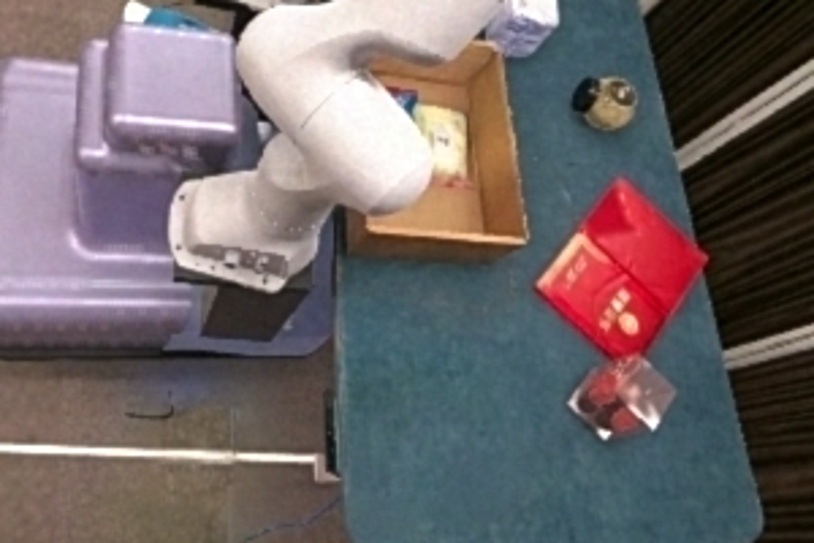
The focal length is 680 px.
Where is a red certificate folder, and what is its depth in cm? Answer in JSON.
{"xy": [590, 286], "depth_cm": 117.4}
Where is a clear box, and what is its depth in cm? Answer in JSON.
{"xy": [638, 400], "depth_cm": 100.2}
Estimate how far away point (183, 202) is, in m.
1.007
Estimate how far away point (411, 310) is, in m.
1.073
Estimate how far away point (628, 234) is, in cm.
123.4
